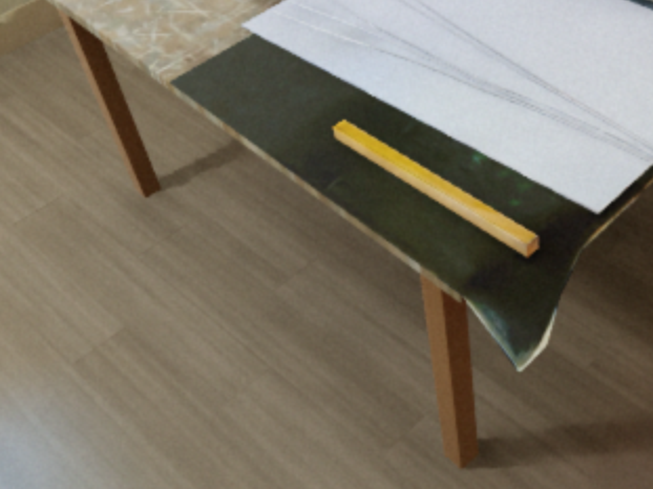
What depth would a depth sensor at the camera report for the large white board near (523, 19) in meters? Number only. 1.71
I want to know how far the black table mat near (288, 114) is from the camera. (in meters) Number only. 1.62
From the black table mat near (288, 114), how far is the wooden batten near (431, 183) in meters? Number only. 0.33
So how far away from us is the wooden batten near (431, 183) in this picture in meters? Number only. 1.40
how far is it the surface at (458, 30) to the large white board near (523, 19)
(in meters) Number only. 0.12
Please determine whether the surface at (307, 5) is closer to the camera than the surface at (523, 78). No
